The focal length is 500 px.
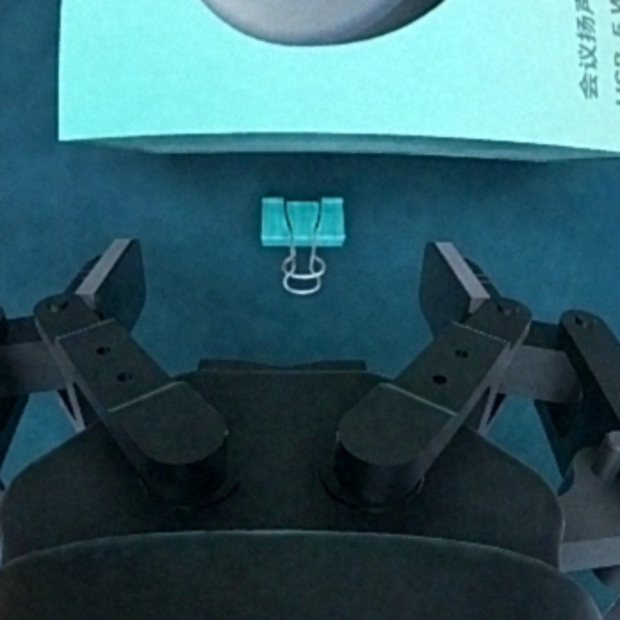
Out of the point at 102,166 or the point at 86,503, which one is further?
the point at 102,166

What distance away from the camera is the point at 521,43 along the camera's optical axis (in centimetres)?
10.4

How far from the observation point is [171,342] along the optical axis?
212 millimetres

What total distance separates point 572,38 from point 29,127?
0.676 ft

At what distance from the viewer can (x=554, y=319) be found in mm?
216

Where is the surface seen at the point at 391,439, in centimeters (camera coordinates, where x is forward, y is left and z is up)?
(6.4, -1.1, -1.7)

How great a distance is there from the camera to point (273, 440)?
0.074 metres

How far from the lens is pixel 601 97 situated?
10.8 cm

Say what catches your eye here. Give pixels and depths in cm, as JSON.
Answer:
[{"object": "teal binder clip", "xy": [277, 225], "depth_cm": 19.0}]

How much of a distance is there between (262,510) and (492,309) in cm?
7.0

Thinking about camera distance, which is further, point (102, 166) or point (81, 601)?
point (102, 166)

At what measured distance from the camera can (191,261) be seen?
203 mm

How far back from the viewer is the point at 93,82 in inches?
4.08

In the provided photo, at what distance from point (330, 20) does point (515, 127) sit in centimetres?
5.1

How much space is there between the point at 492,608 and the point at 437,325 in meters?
0.112

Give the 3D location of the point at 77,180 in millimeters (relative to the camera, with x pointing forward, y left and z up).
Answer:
(191, 98, 53)

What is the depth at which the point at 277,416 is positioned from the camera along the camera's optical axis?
0.079m

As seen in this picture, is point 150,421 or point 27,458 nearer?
point 150,421
